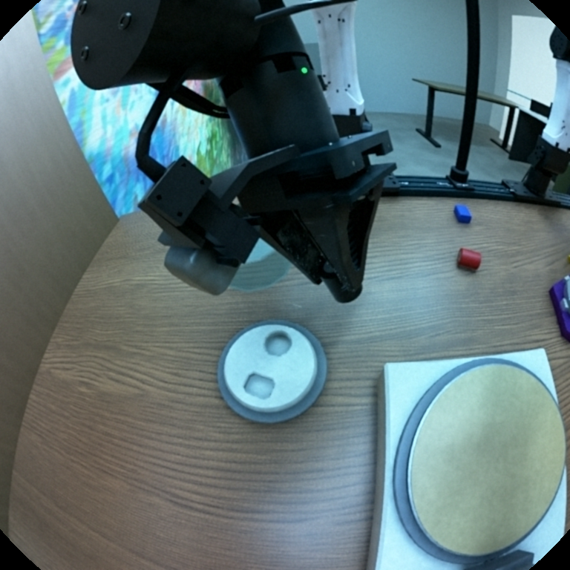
The picture puts the spot at (x=239, y=86) at a depth of 12 centimetres.
The picture puts the spot at (x=111, y=306) at a depth of 37 centimetres.
From where the picture was taken, the spot at (x=215, y=378) is about 27 centimetres away.
Measured from the camera, the spot at (x=239, y=564) is 13 centimetres away.
Looking through the camera, the spot at (x=119, y=448) is about 22 centimetres away.
